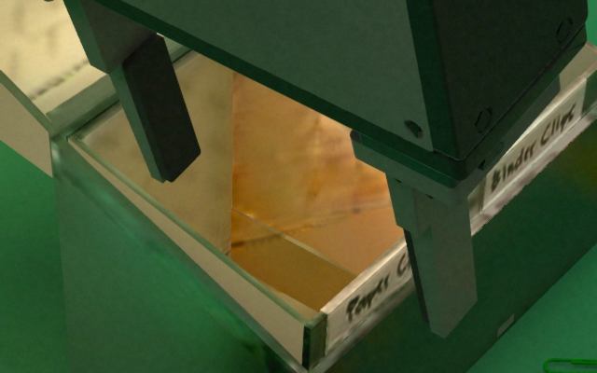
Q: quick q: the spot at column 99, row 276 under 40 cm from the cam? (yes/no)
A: No
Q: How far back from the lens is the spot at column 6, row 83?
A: About 56.3 cm.
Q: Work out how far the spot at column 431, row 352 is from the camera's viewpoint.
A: Looks like 60.5 cm.
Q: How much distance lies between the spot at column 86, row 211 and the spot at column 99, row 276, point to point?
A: Somewhere around 2.5 cm.
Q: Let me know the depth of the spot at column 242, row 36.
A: That's 37.1 cm.
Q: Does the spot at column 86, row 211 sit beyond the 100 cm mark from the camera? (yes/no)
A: No
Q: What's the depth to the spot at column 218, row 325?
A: Roughly 55.4 cm.
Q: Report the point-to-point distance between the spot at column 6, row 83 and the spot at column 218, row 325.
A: Estimated: 9.7 cm.
